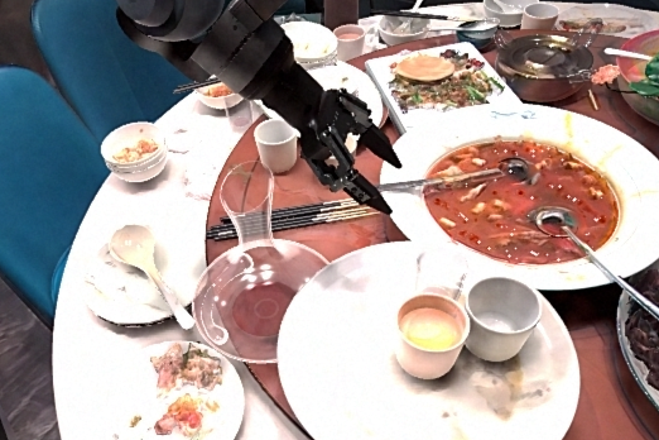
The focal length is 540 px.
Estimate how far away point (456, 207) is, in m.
0.765
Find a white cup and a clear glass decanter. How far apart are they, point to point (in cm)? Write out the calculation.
White cup: pixel (514, 315), depth ≈ 58.4 cm
Clear glass decanter: pixel (245, 280), depth ≈ 65.6 cm
Gap across the image ≈ 30.0 cm
Depth gap = 65.6 − 58.4 = 7.2 cm
Total distance = √(gap across the image² + depth gap²) = √(30.0² + 7.2²) = 30.9 cm
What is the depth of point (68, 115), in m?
1.301
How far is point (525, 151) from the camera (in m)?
0.830
